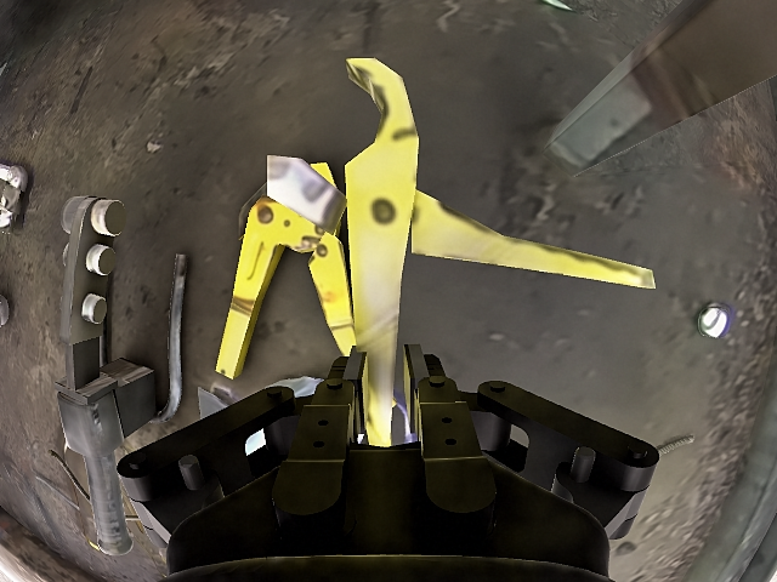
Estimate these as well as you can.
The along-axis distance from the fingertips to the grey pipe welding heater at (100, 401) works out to three inches.
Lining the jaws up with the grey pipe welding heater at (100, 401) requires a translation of nine inches left and three inches down.
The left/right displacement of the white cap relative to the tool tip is fourteen inches right.
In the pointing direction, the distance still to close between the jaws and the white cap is six inches.
